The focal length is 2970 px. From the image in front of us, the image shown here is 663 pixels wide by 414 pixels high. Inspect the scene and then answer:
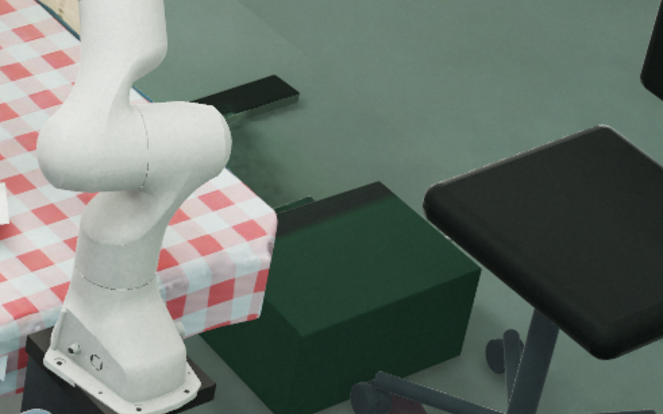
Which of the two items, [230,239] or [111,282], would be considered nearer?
[111,282]

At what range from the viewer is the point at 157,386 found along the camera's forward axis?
392.7 centimetres

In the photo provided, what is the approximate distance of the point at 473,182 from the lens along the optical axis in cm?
492.5

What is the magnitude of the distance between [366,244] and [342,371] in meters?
0.245

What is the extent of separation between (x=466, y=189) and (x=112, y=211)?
3.791 ft

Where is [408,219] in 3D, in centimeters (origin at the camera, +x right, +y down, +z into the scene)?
(13.7, 2.2, 531.6)

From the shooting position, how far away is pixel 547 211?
4.895 meters

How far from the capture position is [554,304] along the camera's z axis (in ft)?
15.507

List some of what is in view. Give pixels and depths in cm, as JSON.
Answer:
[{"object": "office chair", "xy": [589, 264], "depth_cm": 479.3}]

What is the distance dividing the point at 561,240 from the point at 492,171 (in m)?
0.199

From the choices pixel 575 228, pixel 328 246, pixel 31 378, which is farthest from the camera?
pixel 328 246

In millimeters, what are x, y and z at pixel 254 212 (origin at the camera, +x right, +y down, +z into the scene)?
(-113, 8, 4363)

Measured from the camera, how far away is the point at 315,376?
5.083 meters

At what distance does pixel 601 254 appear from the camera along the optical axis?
15.822 ft

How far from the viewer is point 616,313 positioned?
4.699 m

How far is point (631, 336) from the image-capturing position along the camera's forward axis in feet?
15.379

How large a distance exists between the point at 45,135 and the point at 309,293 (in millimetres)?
1380

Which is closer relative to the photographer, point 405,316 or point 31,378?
point 31,378
